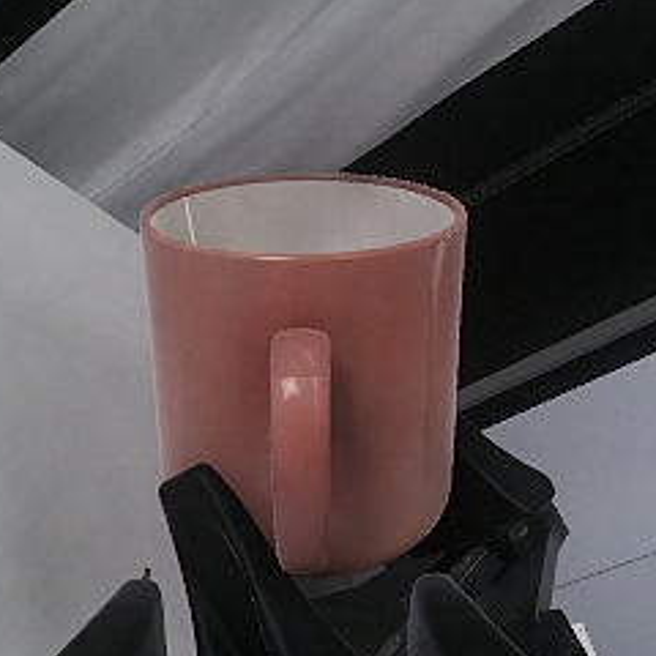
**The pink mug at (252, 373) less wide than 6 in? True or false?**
True

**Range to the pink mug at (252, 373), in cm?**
Its depth is about 16.9 cm.

